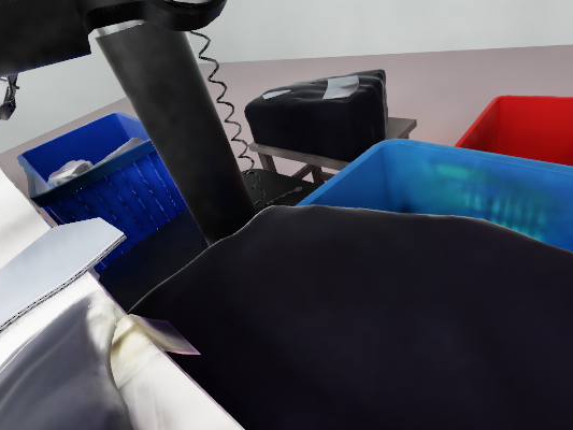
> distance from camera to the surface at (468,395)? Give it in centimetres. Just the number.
23.9
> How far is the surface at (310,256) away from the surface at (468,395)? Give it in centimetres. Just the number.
20.3
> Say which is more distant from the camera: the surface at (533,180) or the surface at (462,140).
surface at (462,140)
